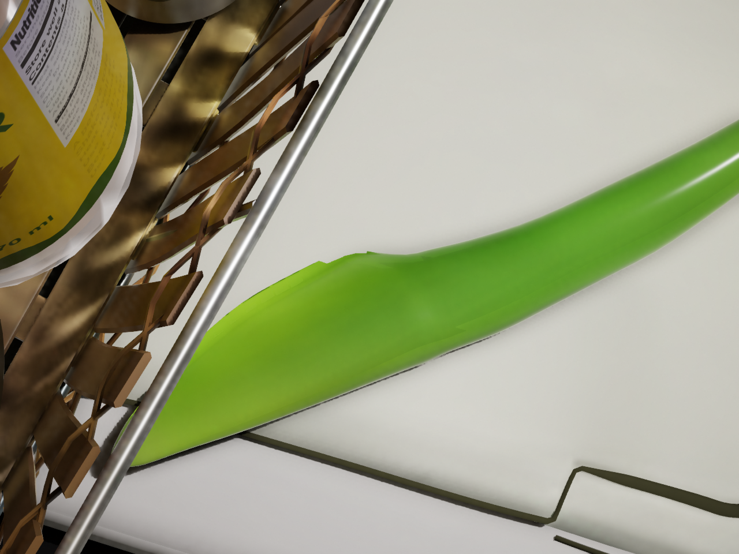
Out of pixel (152, 303) and the basket at (91, 274), which is closer in? pixel (152, 303)
From where this photo was taken, how far away is the green plastic utensil at (338, 323) in centimeters? Number only. 50.6
How far is pixel (522, 509) from where the picture was taken in centimeters? Number only. 51.2
Checking: how far is pixel (154, 285) from my camera right now in centimeters? Number only. 46.5
